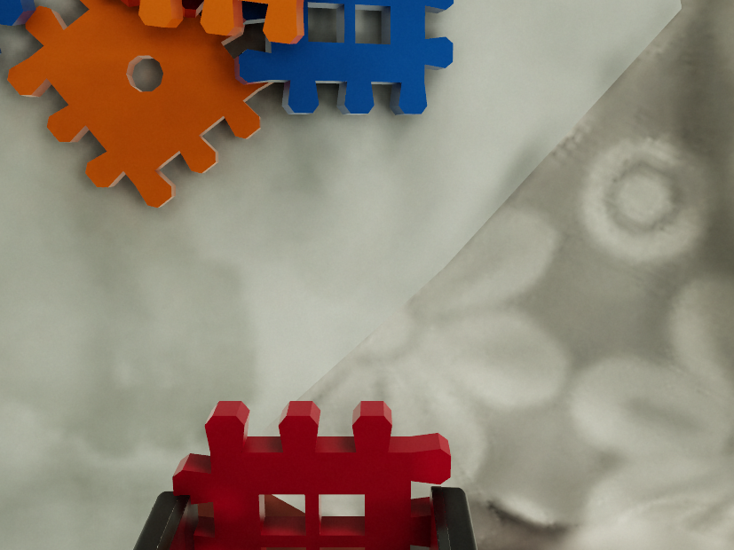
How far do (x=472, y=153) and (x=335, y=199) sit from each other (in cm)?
3.4

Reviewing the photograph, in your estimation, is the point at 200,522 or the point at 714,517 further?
the point at 714,517

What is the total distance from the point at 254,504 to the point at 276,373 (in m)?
0.06

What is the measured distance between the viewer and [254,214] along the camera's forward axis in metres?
0.19

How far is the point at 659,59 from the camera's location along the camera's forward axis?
196mm

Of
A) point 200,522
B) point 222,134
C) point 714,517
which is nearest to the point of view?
point 200,522

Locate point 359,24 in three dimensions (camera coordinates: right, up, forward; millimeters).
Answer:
(-2, 57, 190)

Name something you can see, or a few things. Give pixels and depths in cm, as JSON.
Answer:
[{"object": "orange block", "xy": [105, 66], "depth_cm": 18.1}]

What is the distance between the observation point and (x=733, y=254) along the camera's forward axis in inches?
8.03

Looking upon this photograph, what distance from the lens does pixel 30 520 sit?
0.660 ft

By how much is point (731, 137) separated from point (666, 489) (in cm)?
9.0

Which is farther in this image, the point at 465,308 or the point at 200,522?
the point at 465,308

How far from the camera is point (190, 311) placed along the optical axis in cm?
19.6

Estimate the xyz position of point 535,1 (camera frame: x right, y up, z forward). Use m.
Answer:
(0.039, 0.063, 0.192)

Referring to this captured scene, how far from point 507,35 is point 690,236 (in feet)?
0.22

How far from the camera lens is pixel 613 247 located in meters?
0.20

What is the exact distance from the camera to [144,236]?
193mm

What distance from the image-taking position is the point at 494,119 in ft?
0.64
